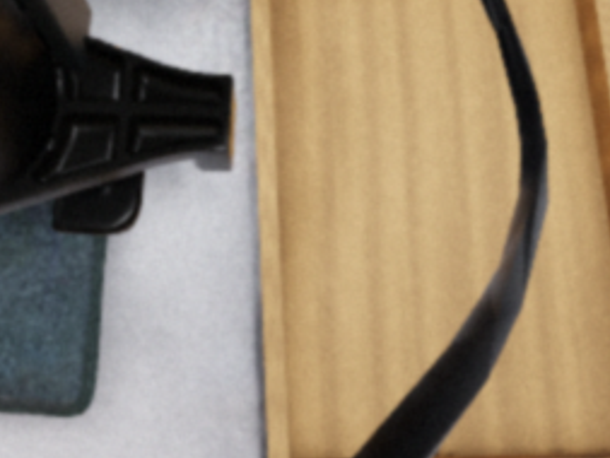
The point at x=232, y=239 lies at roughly 12.2 inches from the camera.
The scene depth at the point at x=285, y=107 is 12.3 inches.
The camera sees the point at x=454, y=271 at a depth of 12.0 inches.
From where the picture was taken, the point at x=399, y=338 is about 11.7 inches away.
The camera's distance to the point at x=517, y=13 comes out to 13.0 inches.
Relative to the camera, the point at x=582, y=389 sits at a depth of 11.8 inches.
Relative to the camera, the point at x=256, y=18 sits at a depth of 11.9 inches.
